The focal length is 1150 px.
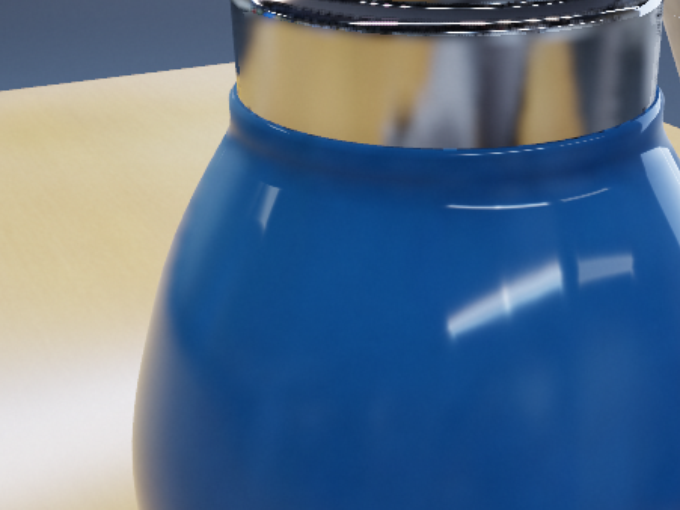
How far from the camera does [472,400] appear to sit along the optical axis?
0.304ft

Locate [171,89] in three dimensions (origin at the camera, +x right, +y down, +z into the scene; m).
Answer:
(-0.128, -0.126, 0.908)

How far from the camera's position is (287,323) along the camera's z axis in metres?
0.097

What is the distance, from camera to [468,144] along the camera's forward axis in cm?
9.3

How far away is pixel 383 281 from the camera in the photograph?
94 millimetres

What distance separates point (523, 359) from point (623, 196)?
17 mm

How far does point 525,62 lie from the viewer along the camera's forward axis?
0.091 m

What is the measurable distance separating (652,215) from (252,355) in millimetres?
37

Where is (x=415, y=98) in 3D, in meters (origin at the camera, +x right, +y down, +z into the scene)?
(0.006, -0.012, 0.092)

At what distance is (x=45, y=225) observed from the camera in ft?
2.167

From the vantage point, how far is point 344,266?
0.095 metres

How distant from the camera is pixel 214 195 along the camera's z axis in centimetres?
10.8

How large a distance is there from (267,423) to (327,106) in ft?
0.089

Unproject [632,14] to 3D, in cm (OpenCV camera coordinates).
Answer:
(2.4, -2.0, 9.5)

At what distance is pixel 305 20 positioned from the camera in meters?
0.094
